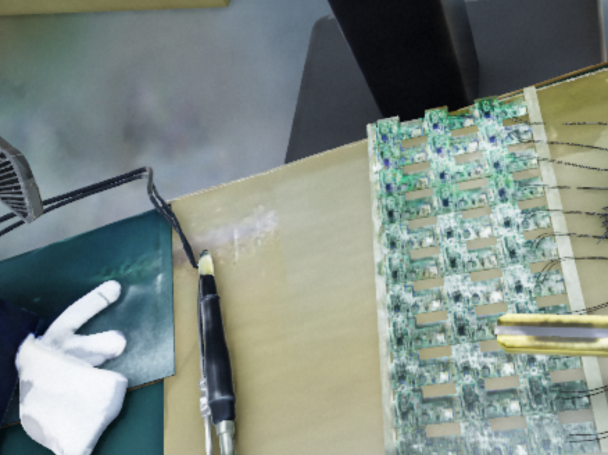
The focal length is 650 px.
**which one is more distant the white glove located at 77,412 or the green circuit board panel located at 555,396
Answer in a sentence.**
Seen from the camera, of the white glove located at 77,412 and the green circuit board panel located at 555,396 the further one is the white glove.

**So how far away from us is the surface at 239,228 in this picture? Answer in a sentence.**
The surface at 239,228 appears at a camera distance of 551 millimetres.

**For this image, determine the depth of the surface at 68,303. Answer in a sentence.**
From where the picture was taken, the surface at 68,303 is about 582 millimetres away.

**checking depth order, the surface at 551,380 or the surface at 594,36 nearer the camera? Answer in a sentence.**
Between the surface at 594,36 and the surface at 551,380, the nearer to the camera turns out to be the surface at 551,380.

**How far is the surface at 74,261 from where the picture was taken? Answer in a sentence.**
In camera coordinates, the surface at 74,261 has a depth of 600 millimetres.

